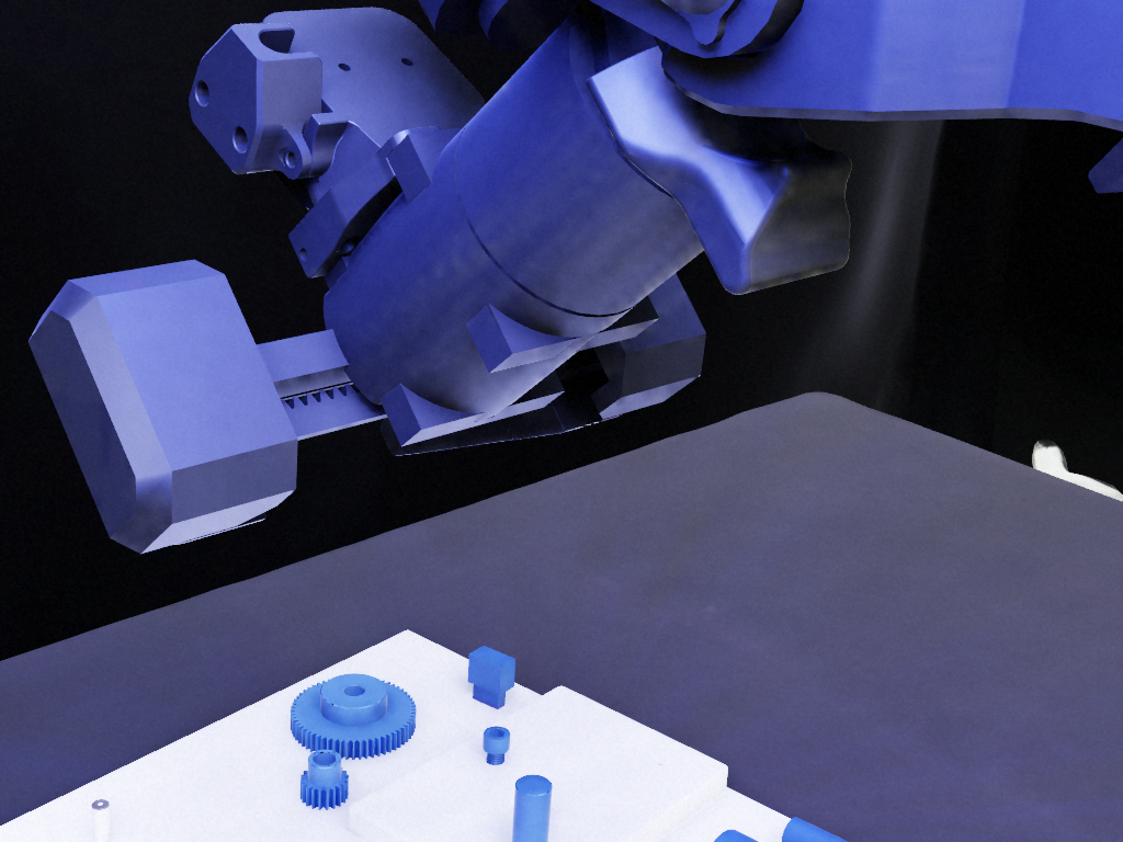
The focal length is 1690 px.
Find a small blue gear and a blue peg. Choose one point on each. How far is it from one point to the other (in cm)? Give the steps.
Small blue gear: pixel (322, 767), depth ≈ 77.3 cm
Blue peg: pixel (537, 829), depth ≈ 72.0 cm
Difference across the image ≈ 10.0 cm
Depth difference = 77.3 - 72.0 = 5.3 cm
Straight-line distance = √(difference across the image² + depth difference²) = √(10.0² + 5.3²) = 11.3 cm
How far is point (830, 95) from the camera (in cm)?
29.0
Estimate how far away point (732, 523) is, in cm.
110.6
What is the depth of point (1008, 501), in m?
1.165
